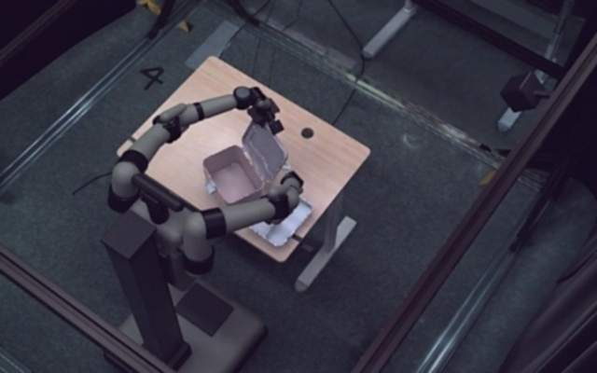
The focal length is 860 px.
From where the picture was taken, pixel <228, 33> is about 4.40 m away.
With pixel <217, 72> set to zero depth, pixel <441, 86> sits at 0.77 m.
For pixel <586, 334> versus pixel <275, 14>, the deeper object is pixel <275, 14>.
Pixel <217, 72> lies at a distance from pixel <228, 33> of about 0.96 m.
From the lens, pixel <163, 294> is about 2.81 m away.
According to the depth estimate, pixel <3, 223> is 3.83 m from the camera.
